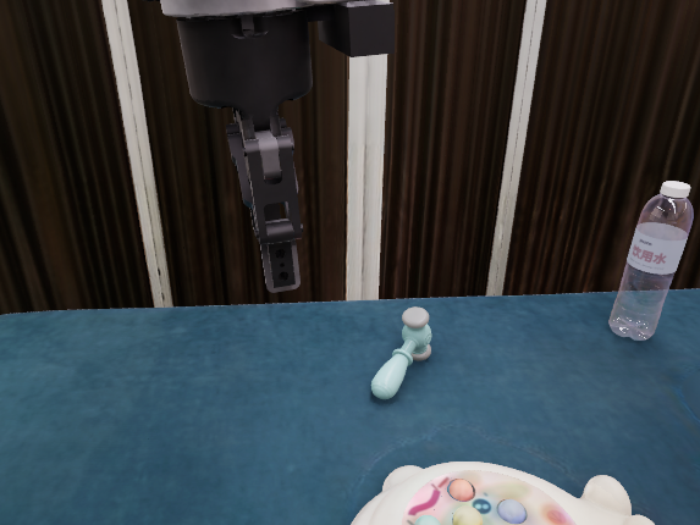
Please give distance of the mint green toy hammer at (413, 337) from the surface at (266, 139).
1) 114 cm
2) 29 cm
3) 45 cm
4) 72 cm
3) 45 cm
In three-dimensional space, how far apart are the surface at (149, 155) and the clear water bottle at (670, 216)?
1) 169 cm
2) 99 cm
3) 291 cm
2) 99 cm
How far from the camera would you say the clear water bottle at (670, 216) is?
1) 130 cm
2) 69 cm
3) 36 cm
2) 69 cm
